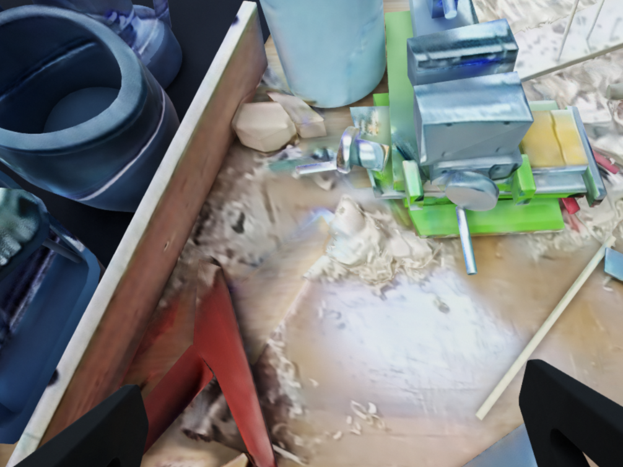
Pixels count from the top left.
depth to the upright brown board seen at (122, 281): 33.3 centimetres
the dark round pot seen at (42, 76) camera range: 45.8 centimetres
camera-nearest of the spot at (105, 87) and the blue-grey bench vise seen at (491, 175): the blue-grey bench vise seen at (491, 175)
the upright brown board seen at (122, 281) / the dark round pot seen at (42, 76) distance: 25.7 centimetres
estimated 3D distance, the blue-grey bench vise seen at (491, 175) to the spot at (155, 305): 31.5 centimetres
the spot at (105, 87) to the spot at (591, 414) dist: 51.2 centimetres
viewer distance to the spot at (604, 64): 44.0 centimetres
